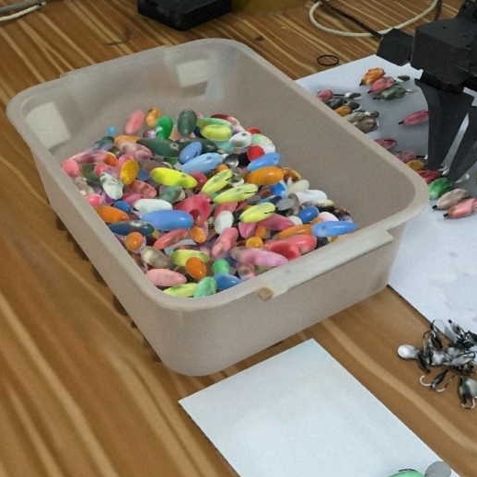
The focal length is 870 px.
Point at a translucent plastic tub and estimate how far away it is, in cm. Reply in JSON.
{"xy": [194, 326], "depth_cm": 52.9}
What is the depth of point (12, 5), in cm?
103.3
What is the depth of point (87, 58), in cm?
94.2
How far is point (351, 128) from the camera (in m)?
0.667
